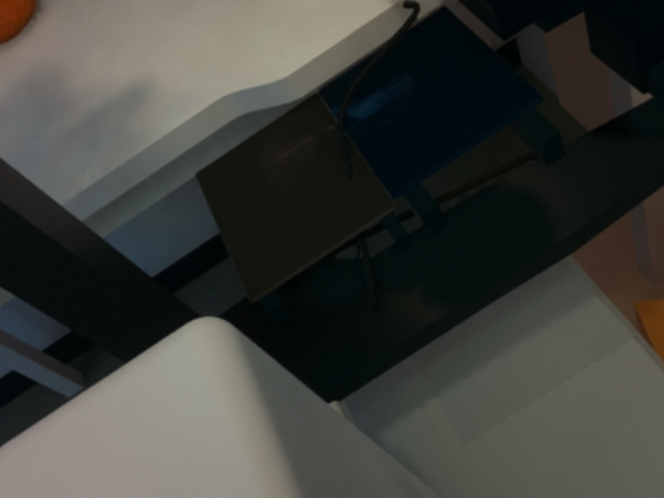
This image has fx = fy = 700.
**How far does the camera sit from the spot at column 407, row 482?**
Around 422 millimeters

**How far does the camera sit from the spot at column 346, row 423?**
Around 365 millimeters

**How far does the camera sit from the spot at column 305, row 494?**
Around 238 millimeters

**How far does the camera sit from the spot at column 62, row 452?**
Around 269 millimeters

